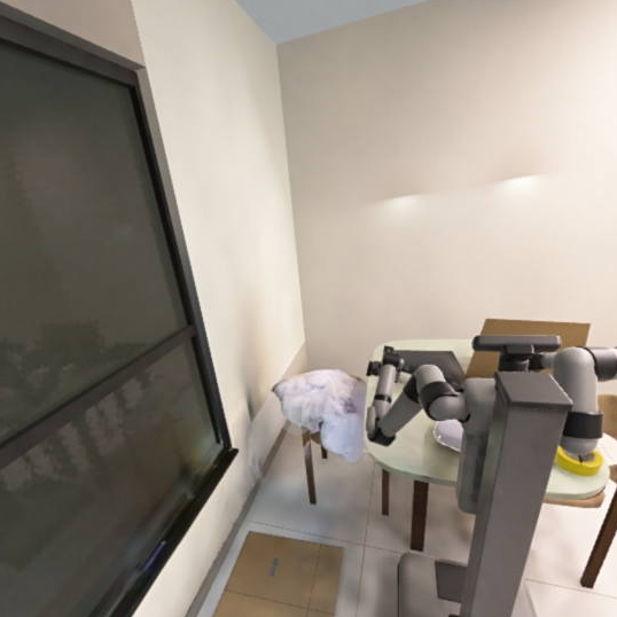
- Estimate the camera's range to point (445, 548).
[A] 11.83 m [B] 1.55 m [C] 3.06 m [D] 6.01 m
- B
- the flat cardboard at (287, 584) further than 2 m from cam
[A] Yes [B] No
- B
- Of point (380, 557) and point (489, 504), which lies nearer to the camera?
[A] point (489, 504) [B] point (380, 557)
- A
- what is distance between the flat cardboard at (287, 584) and point (303, 463)
[A] 0.80 m [B] 0.12 m [C] 0.22 m [D] 0.42 m
- A
- If I drew a straight line from point (380, 557) to point (489, 504), how long would it be?
[A] 0.51 m [B] 1.05 m [C] 0.24 m [D] 0.12 m
- B
- Which is the more faraway one, point (608, 580) or point (567, 392)?
[A] point (608, 580) [B] point (567, 392)
- A
- From the camera, how far is point (598, 366)?
[A] 3.85 m [B] 0.83 m [C] 1.78 m
- B
- Q: distance between point (608, 580) and point (598, 366)?
[A] 0.55 m [B] 1.33 m [C] 0.86 m [D] 0.35 m
- B
